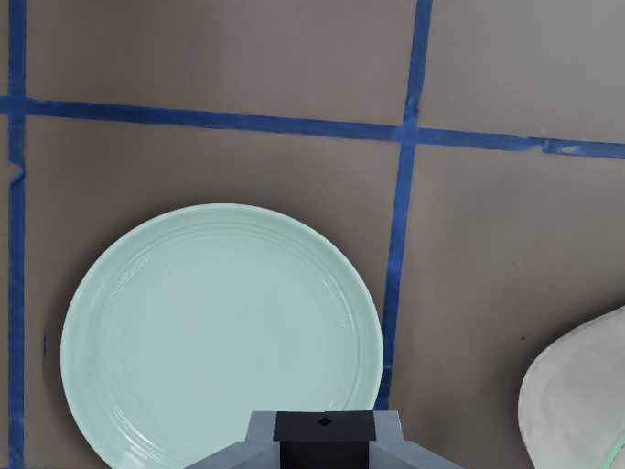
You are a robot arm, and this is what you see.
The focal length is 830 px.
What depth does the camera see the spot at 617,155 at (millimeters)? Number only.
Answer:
541
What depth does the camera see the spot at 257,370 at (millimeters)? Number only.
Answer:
539
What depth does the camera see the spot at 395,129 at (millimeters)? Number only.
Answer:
526
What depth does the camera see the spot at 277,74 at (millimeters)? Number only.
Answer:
513
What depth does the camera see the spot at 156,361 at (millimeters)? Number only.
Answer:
532
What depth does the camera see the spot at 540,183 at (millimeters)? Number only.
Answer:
540
